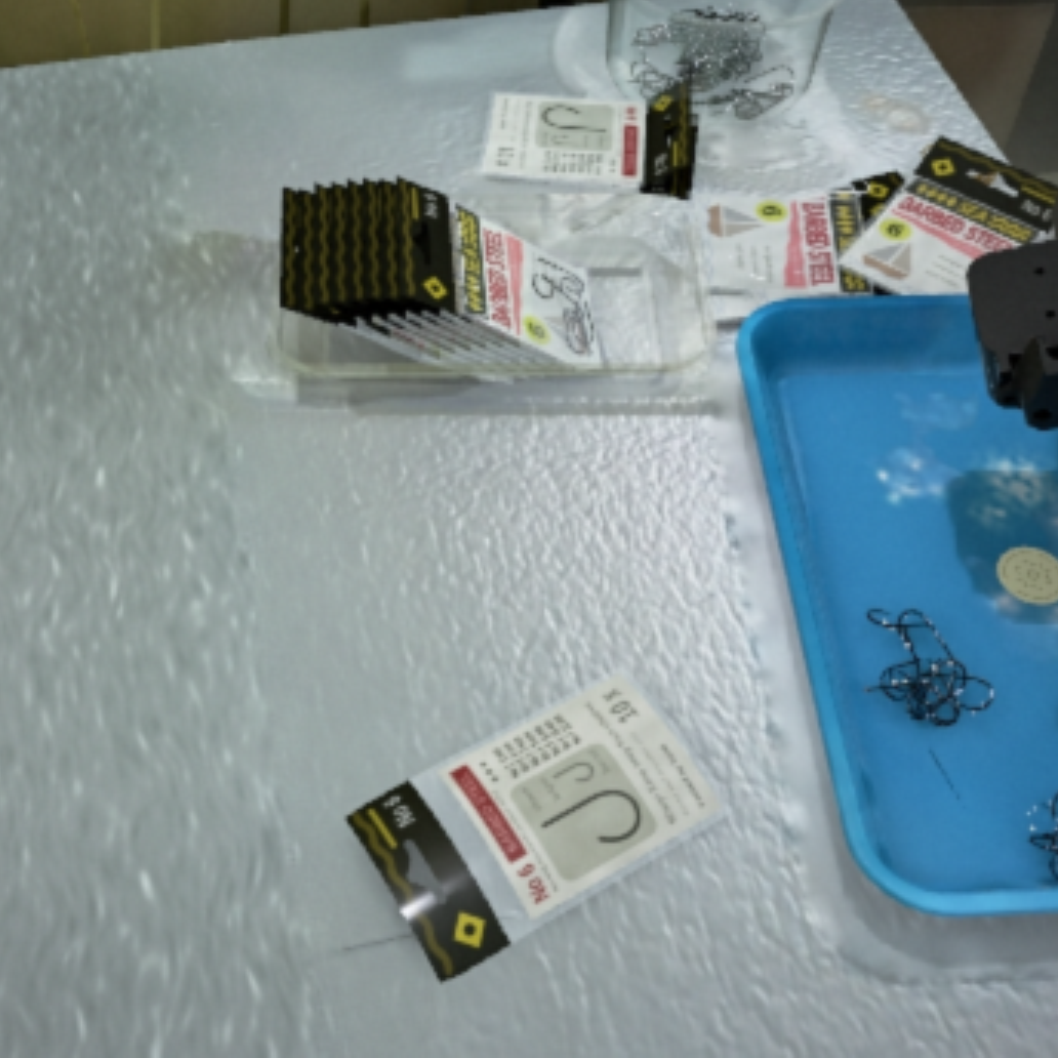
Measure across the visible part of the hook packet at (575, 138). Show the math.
Physical size ≈ 10.5 cm
Opposite edges: (483, 135), (691, 142)
Apparent size = √((691 - 483)² + (142 - 135)²) = 208 px
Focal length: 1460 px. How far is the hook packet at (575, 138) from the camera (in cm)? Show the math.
Depth = focal length × physical size / apparent size = 1460 × 10.5 / 208 = 73.7 cm
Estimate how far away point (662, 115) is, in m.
0.745
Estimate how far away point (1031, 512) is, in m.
0.591
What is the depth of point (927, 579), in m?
0.569
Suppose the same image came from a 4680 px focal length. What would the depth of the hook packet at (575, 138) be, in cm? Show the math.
Depth = focal length × physical size / apparent size = 4680 × 10.5 / 208 = 236.2 cm
